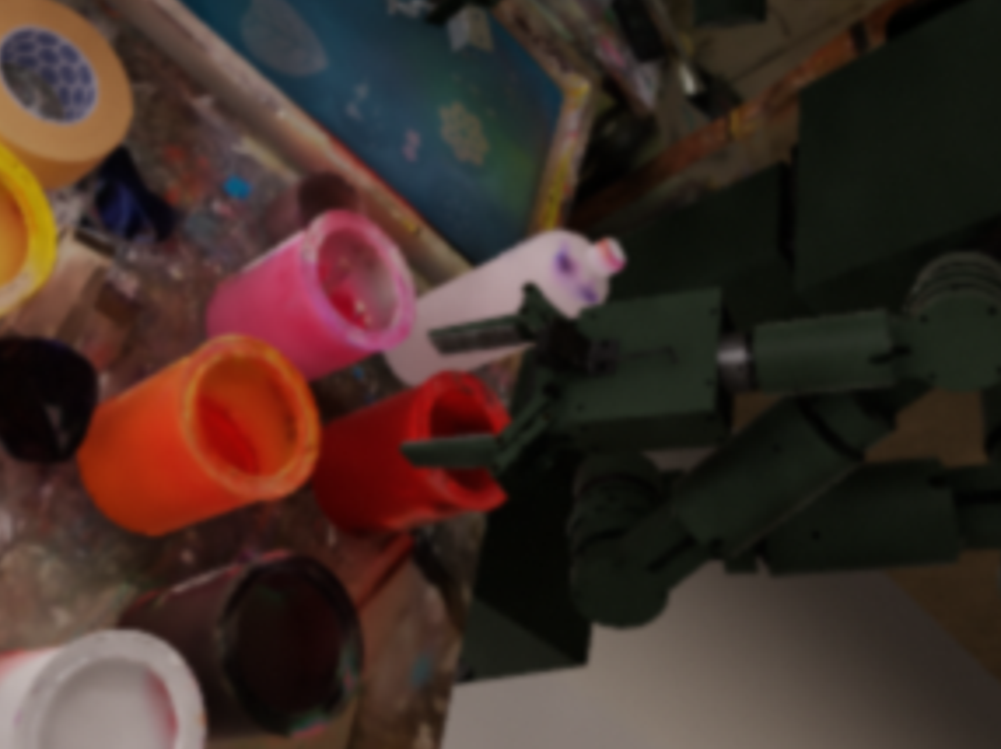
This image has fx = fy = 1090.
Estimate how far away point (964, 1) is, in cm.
109.6
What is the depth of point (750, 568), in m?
0.79
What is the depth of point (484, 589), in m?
1.45
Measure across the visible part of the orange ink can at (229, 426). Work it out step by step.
True size ≈ 17.0 cm
Opposite edges: (91, 496), (307, 388)
Size in the image = √((307 - 91)² + (496 - 388)²) = 241 px
